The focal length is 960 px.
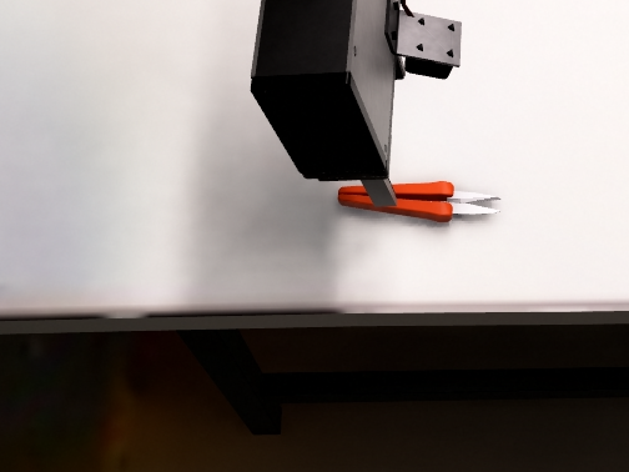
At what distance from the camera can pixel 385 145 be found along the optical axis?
0.467 metres

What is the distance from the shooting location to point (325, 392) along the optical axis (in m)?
1.189

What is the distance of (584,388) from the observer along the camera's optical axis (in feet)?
3.792

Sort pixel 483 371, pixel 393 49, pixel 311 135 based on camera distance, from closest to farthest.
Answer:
1. pixel 311 135
2. pixel 393 49
3. pixel 483 371

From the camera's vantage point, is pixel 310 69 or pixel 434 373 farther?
pixel 434 373

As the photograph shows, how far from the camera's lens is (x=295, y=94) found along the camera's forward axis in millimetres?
411

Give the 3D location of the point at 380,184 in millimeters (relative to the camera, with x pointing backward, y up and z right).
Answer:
(-539, 29, 37)

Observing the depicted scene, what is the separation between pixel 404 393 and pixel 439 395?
0.146 feet

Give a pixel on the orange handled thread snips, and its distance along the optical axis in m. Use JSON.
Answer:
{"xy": [442, 199], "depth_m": 0.613}

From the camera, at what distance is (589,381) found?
115.9 cm

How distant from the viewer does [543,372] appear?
3.837ft

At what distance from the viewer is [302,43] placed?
1.359 ft

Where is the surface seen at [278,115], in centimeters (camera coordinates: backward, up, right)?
(-42.9, 5.3, -1.5)

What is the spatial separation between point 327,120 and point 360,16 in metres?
0.047

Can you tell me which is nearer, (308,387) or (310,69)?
(310,69)

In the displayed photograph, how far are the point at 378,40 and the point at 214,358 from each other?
0.634 metres

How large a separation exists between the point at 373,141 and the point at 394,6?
3.34 inches

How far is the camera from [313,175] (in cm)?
47.8
